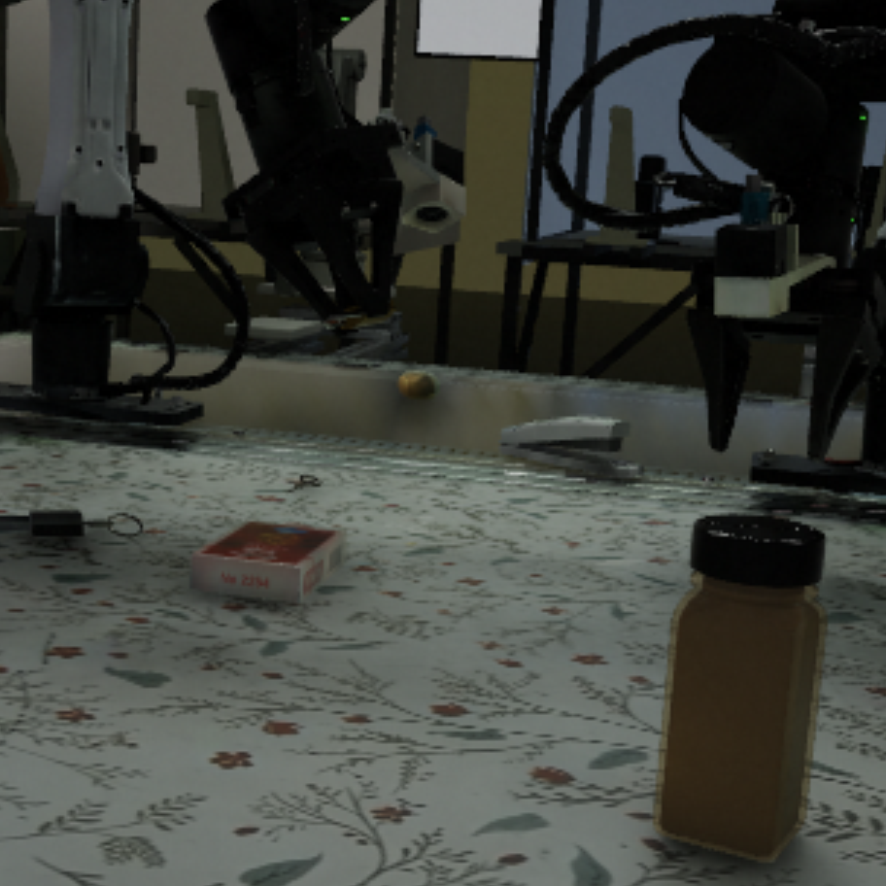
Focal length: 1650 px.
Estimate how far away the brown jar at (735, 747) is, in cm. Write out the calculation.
Physical size ≈ 8.9 cm
Opposite edges: (724, 850), (753, 586)
Size in pixels = √((753 - 724)² + (850 - 586)²) = 266 px
Depth = focal length × physical size / size in pixels = 1650 × 8.9 / 266 = 55.2 cm
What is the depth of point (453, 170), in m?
1.014
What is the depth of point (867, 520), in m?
1.088
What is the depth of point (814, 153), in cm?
92.5
